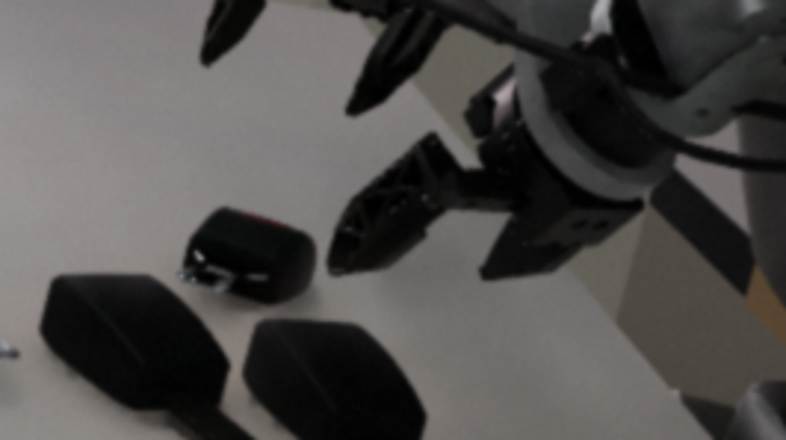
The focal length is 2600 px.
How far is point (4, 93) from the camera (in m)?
1.438
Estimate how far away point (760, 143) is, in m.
1.141
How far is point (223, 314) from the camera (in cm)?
115.0
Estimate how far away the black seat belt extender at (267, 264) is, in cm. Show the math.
Actual size ≈ 6.3 cm
Edge pixels: (189, 238), (313, 280)
Apparent size = √((313 − 189)² + (280 − 238)²) = 131 px
Distance = focal length × actual size ÷ apparent size = 2600 × 6.3 ÷ 131 = 125.0 cm
